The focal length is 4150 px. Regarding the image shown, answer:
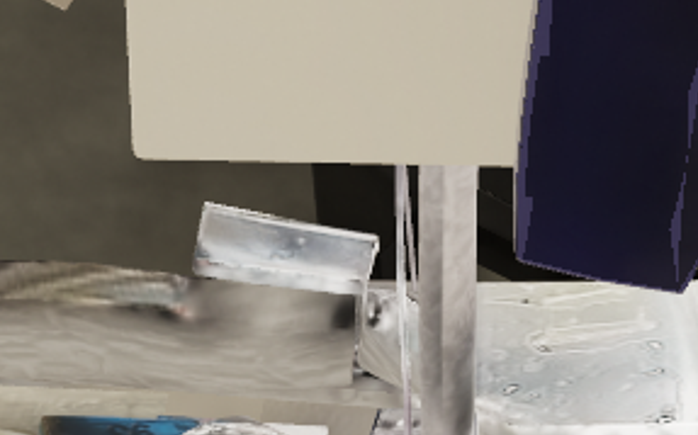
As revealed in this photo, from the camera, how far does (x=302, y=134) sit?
1.364ft

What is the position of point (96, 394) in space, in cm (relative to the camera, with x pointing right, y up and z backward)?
(-3.2, -2.2, -52.3)

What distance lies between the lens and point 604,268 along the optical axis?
1.355 feet

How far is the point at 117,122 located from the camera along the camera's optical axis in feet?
2.331

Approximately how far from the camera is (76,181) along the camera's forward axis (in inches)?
28.22

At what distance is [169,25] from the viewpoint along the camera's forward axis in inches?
16.17

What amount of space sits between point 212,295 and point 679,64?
0.400 feet

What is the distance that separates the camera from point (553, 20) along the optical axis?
399mm

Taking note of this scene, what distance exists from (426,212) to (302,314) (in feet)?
0.222

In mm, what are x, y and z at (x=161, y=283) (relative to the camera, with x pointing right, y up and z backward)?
(-23, -8, -507)

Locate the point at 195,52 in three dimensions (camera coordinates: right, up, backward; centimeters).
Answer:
(-1.5, 1.6, -41.2)

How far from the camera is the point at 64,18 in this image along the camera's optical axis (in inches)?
27.60

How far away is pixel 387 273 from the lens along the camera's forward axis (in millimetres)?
602

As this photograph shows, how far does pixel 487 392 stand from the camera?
518 mm
